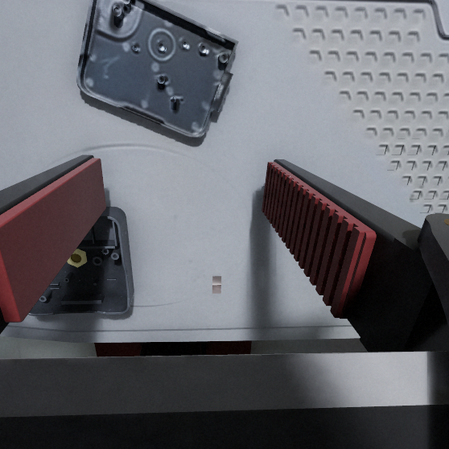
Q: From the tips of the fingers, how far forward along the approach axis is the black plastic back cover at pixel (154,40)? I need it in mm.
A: approx. 16mm
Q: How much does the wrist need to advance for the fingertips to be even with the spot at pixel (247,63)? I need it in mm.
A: approx. 18mm
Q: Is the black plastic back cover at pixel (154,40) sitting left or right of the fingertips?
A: left
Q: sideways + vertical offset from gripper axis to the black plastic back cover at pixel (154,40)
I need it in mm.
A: left: 11mm, up: 54mm
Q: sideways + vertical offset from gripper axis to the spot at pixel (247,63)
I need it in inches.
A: right: 1.1in, up: 1.8in
